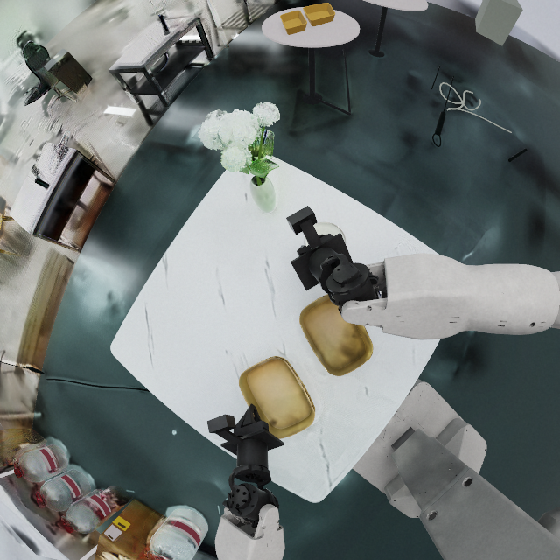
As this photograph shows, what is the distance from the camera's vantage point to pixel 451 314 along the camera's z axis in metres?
0.298

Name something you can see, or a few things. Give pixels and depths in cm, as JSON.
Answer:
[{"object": "gold container", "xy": [271, 383], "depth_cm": 56.5}, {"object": "white flowers", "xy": [234, 141], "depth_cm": 41.8}, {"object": "pale green vase", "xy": [264, 191], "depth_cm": 55.6}]

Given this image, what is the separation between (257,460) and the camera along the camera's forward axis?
1.303 feet

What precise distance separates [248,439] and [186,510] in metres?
1.404

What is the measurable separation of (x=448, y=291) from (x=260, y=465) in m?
0.399

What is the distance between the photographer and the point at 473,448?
792 millimetres

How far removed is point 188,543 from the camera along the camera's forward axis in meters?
0.906

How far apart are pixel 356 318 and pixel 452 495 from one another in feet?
1.902

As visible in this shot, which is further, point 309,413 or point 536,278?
point 309,413

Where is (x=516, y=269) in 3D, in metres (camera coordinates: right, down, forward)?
(0.325, -0.014, 0.277)

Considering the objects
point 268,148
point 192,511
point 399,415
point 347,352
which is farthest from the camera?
point 192,511

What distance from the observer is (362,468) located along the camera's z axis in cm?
96.6

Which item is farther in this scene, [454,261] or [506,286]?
[454,261]

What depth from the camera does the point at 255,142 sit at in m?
0.504

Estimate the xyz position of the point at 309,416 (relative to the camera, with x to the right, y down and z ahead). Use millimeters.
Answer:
(63, 294, 540)

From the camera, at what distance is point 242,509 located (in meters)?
0.314

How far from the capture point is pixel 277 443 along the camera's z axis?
44.7cm

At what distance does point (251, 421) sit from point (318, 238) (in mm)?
350
